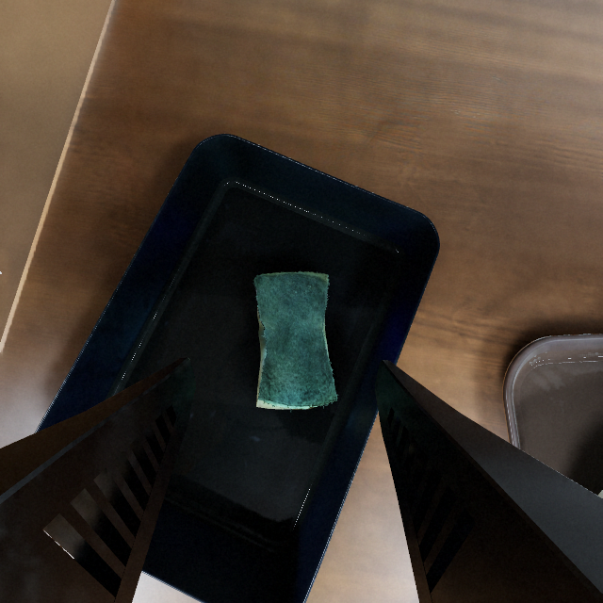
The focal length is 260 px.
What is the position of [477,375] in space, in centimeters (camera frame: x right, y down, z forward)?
(14.0, 5.9, 20.5)

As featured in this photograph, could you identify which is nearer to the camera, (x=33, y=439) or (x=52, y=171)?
(x=33, y=439)

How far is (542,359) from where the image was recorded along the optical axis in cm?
20.3

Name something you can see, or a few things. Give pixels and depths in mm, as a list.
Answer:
- green sponge (290, 336): 181 mm

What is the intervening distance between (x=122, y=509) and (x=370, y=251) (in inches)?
8.07

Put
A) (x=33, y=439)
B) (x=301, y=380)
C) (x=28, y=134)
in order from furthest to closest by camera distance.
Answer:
(x=28, y=134) > (x=301, y=380) > (x=33, y=439)

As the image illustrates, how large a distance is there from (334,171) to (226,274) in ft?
0.43

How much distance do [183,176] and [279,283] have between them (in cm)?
10.0

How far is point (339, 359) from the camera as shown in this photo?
0.20 metres

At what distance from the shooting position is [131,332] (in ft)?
0.62

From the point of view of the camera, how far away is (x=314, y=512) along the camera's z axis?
0.571ft

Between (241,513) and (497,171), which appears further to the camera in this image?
(497,171)

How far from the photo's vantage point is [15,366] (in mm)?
202

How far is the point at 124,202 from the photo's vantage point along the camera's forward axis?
0.22 meters

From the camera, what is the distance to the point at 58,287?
211 mm

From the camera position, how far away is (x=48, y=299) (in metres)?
0.21

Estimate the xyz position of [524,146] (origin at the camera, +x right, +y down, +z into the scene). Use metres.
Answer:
(0.202, -0.140, 0.233)

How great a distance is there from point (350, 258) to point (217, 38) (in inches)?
9.81
